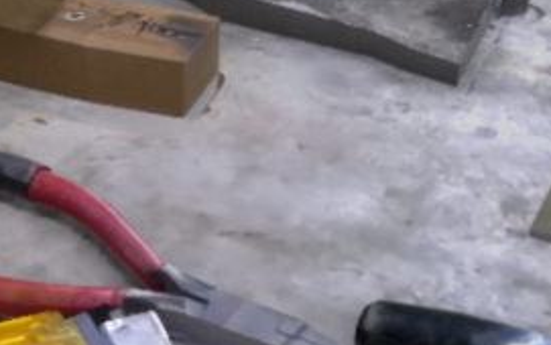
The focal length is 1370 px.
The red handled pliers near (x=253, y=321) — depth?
~0.316 meters
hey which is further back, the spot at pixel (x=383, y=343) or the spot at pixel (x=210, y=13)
The spot at pixel (x=210, y=13)
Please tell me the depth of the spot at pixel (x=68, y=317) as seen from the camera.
~0.320 meters
